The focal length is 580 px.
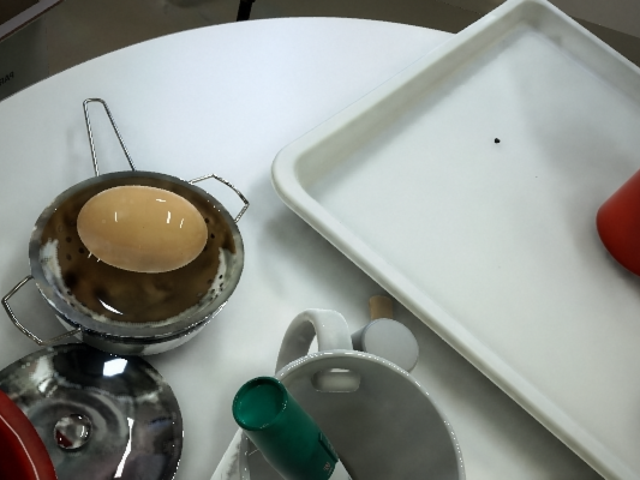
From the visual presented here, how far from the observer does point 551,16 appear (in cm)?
61.0

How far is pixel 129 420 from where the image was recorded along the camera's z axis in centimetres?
26.8

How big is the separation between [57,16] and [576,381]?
152.8 centimetres

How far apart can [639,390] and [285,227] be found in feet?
0.850

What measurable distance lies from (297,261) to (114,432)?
0.473 feet

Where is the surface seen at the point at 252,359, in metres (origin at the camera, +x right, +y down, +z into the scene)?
(-0.036, 0.065, 0.313)

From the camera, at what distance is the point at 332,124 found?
1.287 ft

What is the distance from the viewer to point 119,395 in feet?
0.897

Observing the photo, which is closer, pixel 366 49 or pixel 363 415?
pixel 363 415

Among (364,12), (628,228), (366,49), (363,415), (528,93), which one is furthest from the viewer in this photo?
(364,12)

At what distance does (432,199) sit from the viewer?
42.1 centimetres

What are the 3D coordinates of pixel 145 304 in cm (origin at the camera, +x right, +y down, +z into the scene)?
(-9.1, 3.4, 30.5)

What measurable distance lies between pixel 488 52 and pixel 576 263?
0.248 metres

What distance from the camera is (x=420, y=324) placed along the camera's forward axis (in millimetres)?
360

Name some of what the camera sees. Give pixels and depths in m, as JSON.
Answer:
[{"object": "brown egg", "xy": [112, 228], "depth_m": 0.282}]

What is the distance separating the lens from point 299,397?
0.248m

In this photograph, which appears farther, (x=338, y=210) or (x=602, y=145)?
(x=602, y=145)

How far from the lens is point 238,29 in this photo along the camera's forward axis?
1.553 ft
